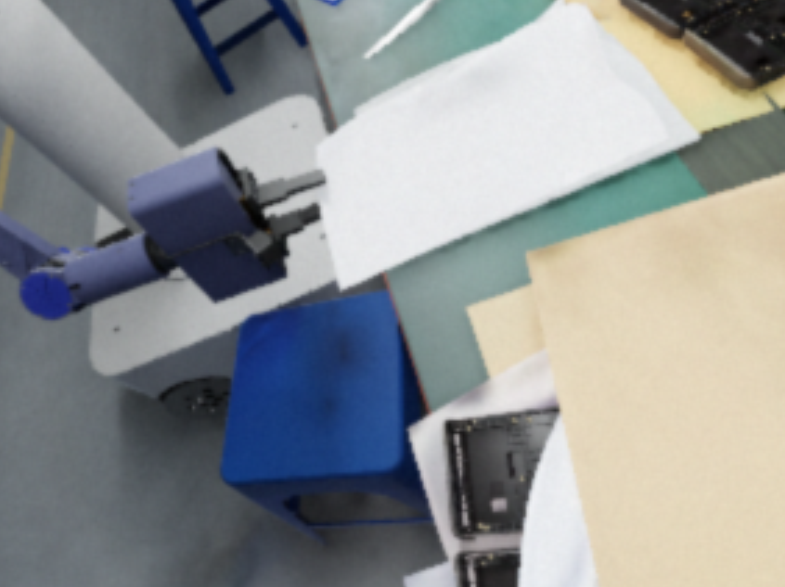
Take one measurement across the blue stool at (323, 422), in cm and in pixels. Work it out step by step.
Actual size ~ 28.3 cm
Opposite edges: (223, 441), (419, 405)
Size in the image = sqrt((419 - 223)**2 + (441 - 405)**2) = 199 px
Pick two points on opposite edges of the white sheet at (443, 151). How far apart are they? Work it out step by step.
Actual size ~ 27.1 cm
Opposite edges: (320, 209), (614, 72)
Size in the image = sqrt((614 - 320)**2 + (209 - 72)**2) = 324 px
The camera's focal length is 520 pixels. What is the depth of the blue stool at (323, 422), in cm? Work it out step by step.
Distance = focal length * actual size / size in the image = 520 * 28.3 / 199 = 73.9 cm
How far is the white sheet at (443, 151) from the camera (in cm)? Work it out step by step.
Distance = focal length * actual size / size in the image = 520 * 27.1 / 324 = 43.5 cm
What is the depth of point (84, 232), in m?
1.768
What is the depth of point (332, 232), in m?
0.463
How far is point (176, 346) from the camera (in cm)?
97.0
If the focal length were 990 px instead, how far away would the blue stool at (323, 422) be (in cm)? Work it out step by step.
Distance = focal length * actual size / size in the image = 990 * 28.3 / 199 = 140.8 cm
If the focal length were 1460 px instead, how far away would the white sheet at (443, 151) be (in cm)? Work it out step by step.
Distance = focal length * actual size / size in the image = 1460 * 27.1 / 324 = 122.1 cm
